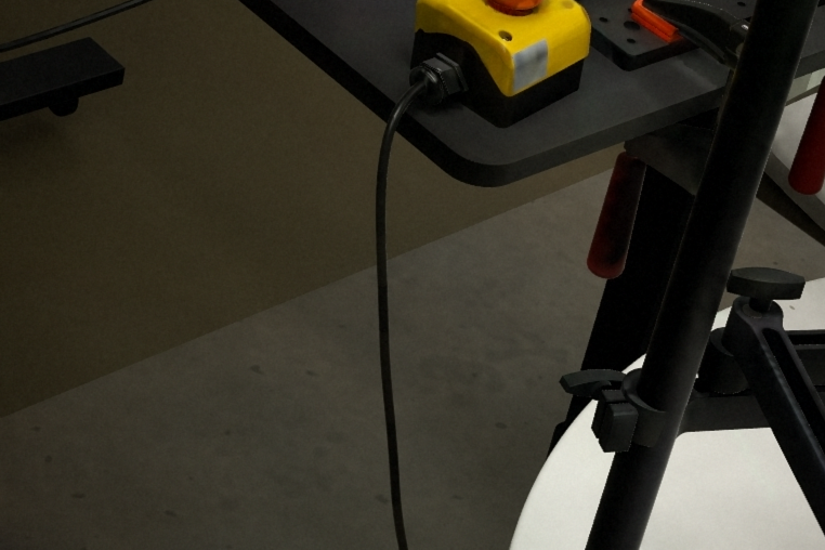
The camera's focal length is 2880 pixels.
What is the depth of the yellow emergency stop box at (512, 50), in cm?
177.7
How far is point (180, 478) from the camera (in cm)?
263.5
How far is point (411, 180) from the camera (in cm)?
309.1
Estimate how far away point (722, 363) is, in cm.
143.1
